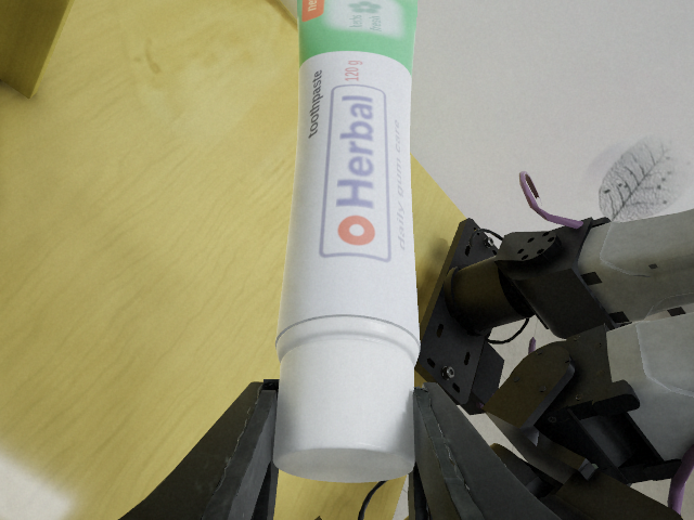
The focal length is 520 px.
Which object lies further away from the lens, pixel 298,425 or pixel 575,353?
Pixel 575,353.
Seen from the camera, which is farther off, pixel 362,104 or pixel 633,20?
Pixel 633,20.
Out of pixel 236,275 and pixel 359,260, which is closer in?
Pixel 359,260.
Tell me the distance from the camera to pixel 655,408. [centimetres]
25.4 cm.
I want to know how far pixel 633,20 is from pixel 298,425. [centimetres]
51.5 cm.
How far do you reckon pixel 362,104 is from pixel 655,408 in centimetres?
22.4 cm.
